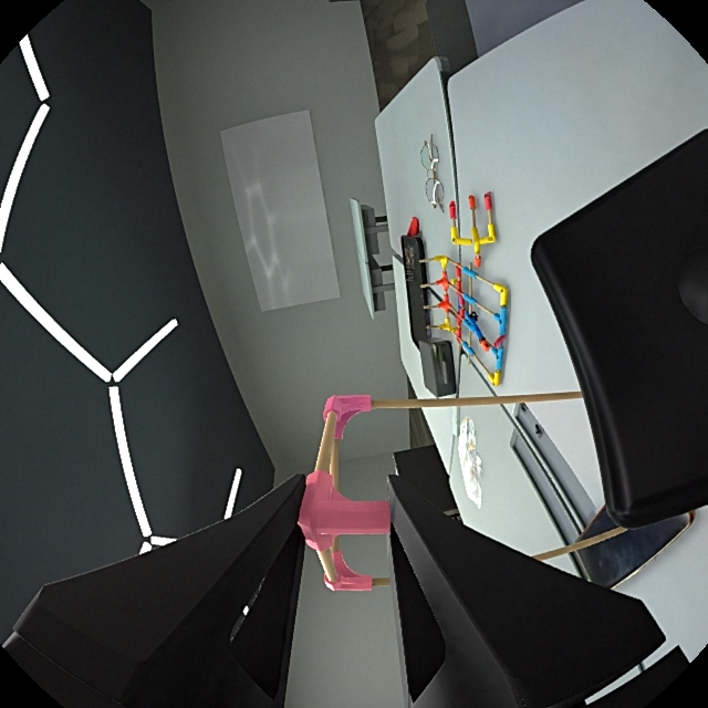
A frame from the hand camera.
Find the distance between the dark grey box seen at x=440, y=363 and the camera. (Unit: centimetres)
67.1cm

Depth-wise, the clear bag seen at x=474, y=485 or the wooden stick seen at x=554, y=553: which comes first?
the wooden stick

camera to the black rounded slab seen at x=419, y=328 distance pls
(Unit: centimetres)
90.5cm

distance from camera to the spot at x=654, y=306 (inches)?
0.9in

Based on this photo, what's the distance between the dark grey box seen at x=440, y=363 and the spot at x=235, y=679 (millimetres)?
678mm

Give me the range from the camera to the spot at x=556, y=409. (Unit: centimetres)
30.3cm

